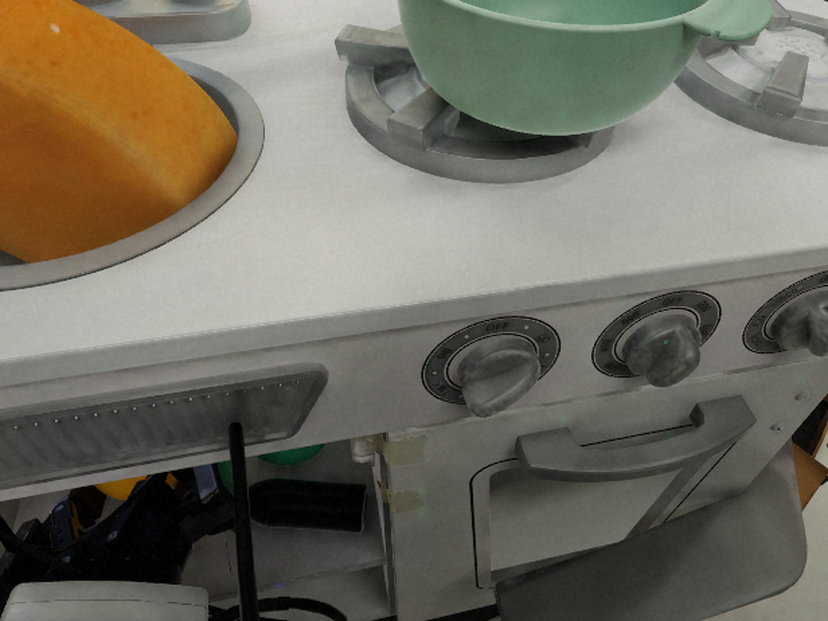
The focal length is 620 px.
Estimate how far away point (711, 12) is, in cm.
19.9
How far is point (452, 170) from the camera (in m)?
0.256
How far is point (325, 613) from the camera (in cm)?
28.4
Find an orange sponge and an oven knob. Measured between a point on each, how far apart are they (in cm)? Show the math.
Orange sponge: pixel (45, 113), depth ~ 20.4 cm
Oven knob: pixel (651, 348), depth ~ 26.0 cm
Offset in the image plane ~ 23.1 cm
Depth offset = 26.0 - 20.4 = 5.6 cm
Total distance = sqrt(offset in the image plane**2 + depth offset**2) = sqrt(23.1**2 + 5.6**2) = 23.8 cm
